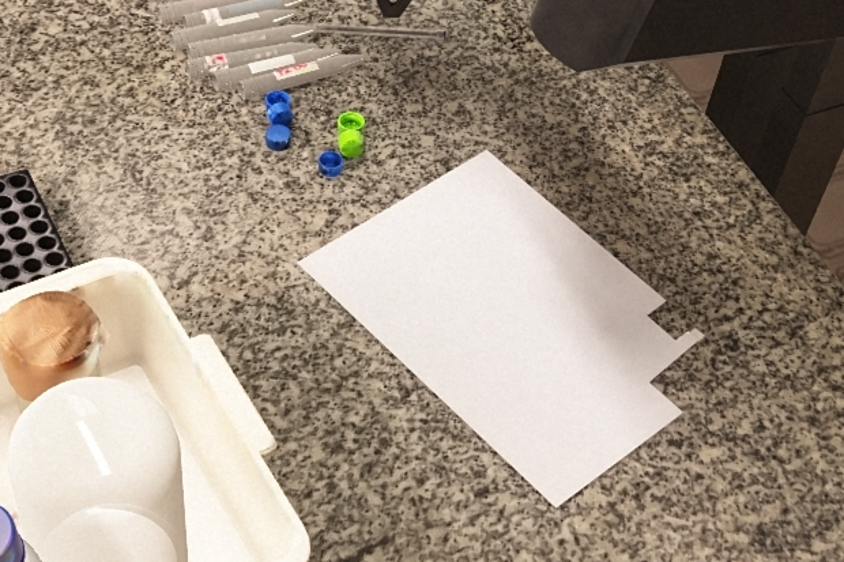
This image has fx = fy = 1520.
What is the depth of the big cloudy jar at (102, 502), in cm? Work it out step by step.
True span ≈ 10.0 cm
Edge pixels: (17, 509), (183, 497)
Apparent span = √((183 − 17)² + (509 − 497)²) = 166 px
Distance from the camera = focal length × true span ÷ apparent span = 1520 × 10.0 ÷ 166 = 91.6 cm
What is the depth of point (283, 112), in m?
1.28
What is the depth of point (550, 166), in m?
1.29
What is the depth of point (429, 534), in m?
1.08
